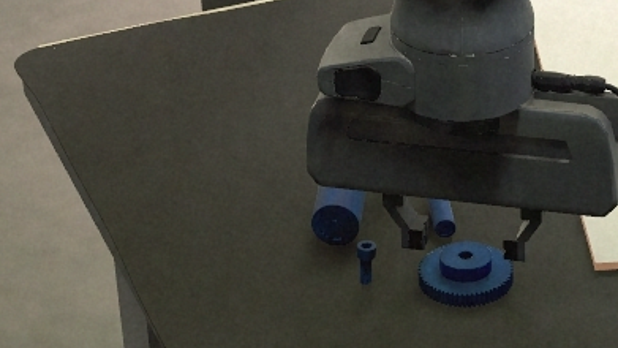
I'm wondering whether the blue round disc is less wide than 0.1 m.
yes
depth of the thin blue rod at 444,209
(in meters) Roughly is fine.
roughly 1.5 m
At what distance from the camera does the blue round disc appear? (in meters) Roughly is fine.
roughly 1.4 m
